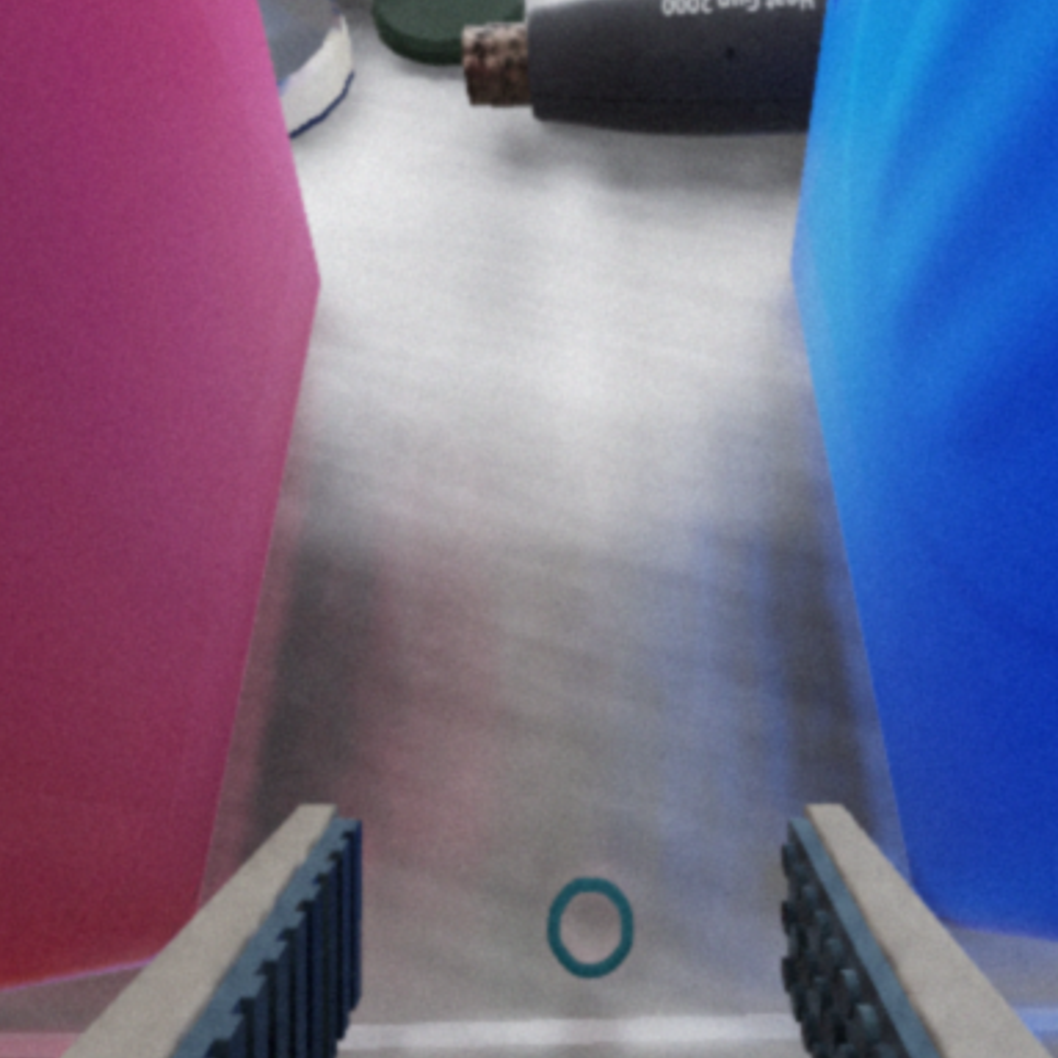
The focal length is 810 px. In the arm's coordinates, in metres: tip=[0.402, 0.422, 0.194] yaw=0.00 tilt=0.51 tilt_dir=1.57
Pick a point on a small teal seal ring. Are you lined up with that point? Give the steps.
Small teal seal ring: pixel (573, 885)
Going straight down, the gripper lands at: (585, 888)
Error right in the picture ≈ -0.003 m
Error up in the picture ≈ 0.001 m
Picture right, in the arm's axes = (cos(yaw), sin(yaw)) = (cos(0.00), sin(0.00)) = (1.000, 0.000)
Picture up, in the arm's axes = (-sin(yaw), cos(yaw)) = (0.000, 1.000)
Move = error right × picture right + error up × picture up = -0.003 × (1.000, 0.000) + 0.001 × (0.000, 1.000) = (-0.003, 0.001) m
Goal = tip + move = (0.402, 0.422) + (-0.003, 0.001) = (0.399, 0.423) m
Distance to move = √((-0.003)² + 0.001²) = 0.003 m
Lined up (within 0.02 m)? 0.003 < 0.02, so yes
